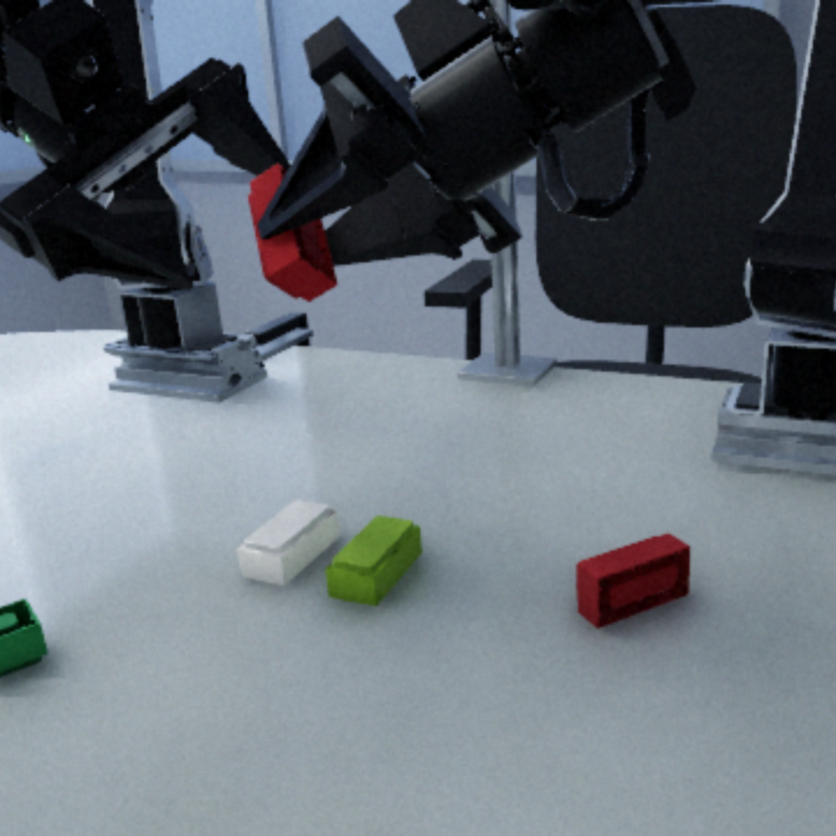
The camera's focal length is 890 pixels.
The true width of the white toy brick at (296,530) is 37mm.
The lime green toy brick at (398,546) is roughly 36mm across.
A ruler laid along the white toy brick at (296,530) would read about 66mm.
